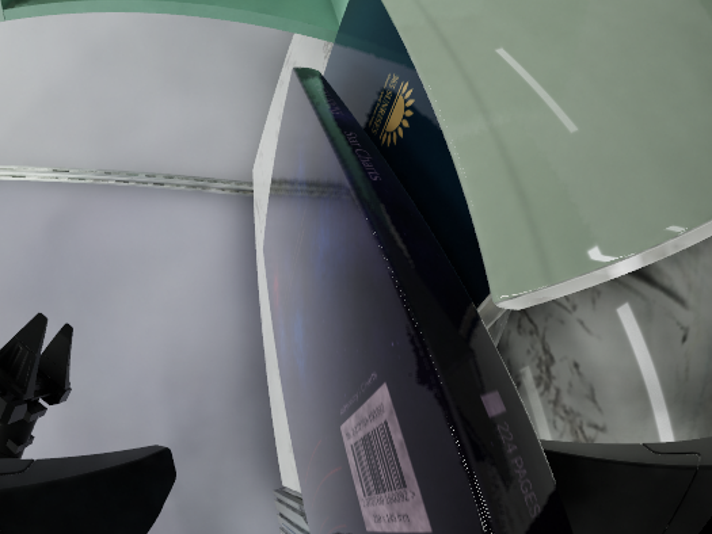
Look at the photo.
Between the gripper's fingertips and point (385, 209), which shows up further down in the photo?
the gripper's fingertips
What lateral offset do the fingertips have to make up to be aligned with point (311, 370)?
0.9 cm to the left
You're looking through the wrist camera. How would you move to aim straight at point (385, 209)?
1.0 cm to the right, 6.3 cm up
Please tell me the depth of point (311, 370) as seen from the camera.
11.6 cm
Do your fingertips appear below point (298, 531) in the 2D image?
no
